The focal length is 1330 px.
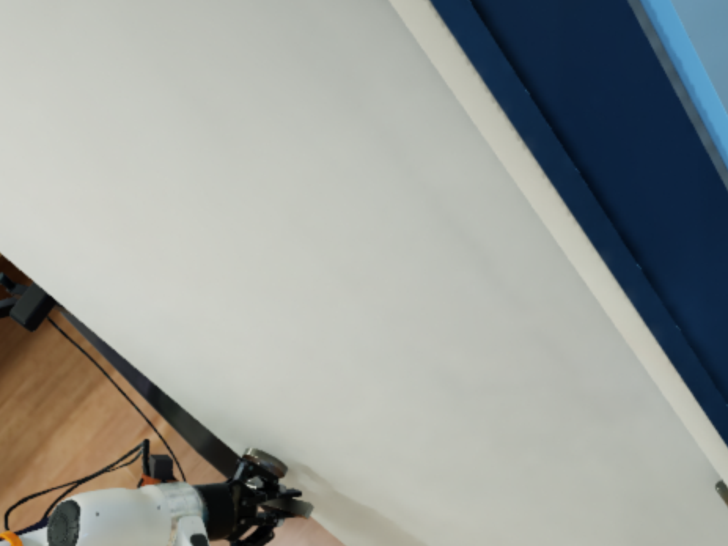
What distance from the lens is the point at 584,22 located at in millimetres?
851

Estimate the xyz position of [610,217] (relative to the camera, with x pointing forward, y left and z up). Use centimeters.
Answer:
(93.4, -17.2, 3.8)

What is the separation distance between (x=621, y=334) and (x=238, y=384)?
68.0 cm

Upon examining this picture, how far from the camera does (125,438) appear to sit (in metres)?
3.52

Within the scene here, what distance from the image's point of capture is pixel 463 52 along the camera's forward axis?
0.78 m

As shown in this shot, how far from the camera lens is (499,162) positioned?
3.085 feet

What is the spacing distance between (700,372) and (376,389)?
0.48 meters

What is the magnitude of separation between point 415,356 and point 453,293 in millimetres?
171

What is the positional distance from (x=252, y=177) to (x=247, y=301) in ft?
0.90

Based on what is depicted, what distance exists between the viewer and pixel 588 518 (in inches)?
59.13

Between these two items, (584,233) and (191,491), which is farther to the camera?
(191,491)

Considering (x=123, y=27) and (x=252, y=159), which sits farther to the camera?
(x=252, y=159)

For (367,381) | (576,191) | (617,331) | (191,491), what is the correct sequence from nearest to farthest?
(576,191), (617,331), (367,381), (191,491)

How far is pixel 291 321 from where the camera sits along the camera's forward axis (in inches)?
53.86

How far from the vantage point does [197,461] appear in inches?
130.88

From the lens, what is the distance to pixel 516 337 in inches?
46.24

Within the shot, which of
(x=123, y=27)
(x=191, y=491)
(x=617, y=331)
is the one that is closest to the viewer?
(x=123, y=27)

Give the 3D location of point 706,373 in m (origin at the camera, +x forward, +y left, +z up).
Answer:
(1.032, -0.265, -0.078)

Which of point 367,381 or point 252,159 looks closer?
point 252,159

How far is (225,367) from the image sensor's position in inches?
62.36

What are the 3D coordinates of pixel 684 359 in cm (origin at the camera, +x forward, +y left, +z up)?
(100.9, -24.2, -6.5)

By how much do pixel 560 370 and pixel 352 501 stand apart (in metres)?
0.72

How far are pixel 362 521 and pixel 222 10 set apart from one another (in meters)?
1.14
